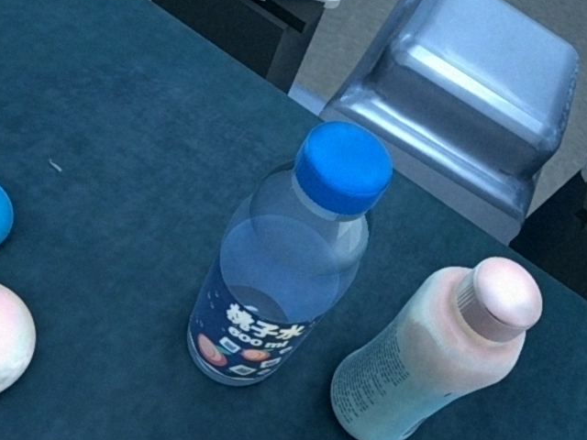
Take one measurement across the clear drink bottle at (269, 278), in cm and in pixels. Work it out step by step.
Physical size ≈ 6.2 cm
Edges: (220, 248), (325, 312)
Size in pixels = √((325 - 220)² + (312 - 248)²) = 123 px
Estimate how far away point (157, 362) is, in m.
0.393
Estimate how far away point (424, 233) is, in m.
0.539
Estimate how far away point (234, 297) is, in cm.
31.6
